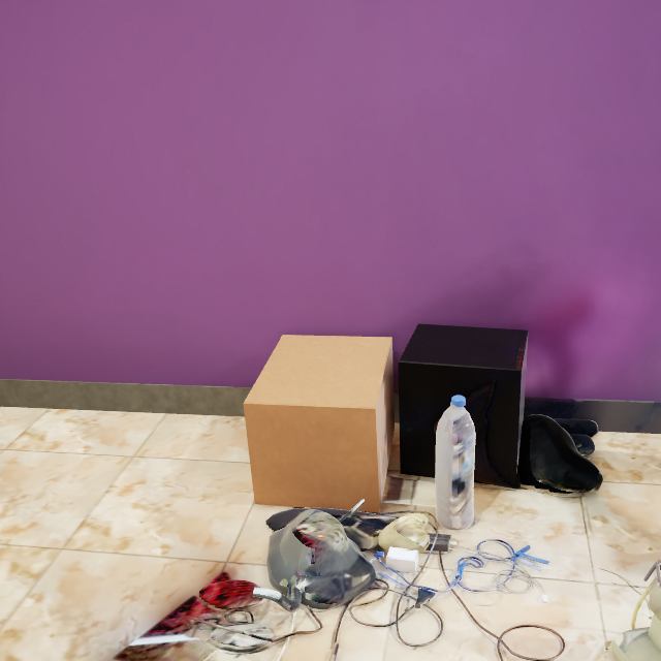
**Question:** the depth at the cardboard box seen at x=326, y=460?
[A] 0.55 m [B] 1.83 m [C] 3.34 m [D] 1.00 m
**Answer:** [B] 1.83 m

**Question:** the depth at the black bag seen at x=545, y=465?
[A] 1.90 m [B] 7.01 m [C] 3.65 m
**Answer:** [A] 1.90 m

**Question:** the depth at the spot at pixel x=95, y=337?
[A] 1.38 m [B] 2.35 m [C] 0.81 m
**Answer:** [B] 2.35 m

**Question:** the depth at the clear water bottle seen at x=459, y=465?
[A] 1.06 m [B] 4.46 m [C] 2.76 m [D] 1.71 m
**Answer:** [D] 1.71 m

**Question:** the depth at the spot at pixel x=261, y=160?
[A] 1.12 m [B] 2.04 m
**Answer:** [B] 2.04 m

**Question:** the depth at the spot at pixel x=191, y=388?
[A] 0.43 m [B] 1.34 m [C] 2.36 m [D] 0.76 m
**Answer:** [C] 2.36 m

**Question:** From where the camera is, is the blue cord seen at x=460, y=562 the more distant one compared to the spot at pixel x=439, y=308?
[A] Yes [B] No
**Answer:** [B] No

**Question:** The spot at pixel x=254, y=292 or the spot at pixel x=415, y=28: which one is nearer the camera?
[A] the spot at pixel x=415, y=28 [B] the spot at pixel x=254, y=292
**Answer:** [A] the spot at pixel x=415, y=28

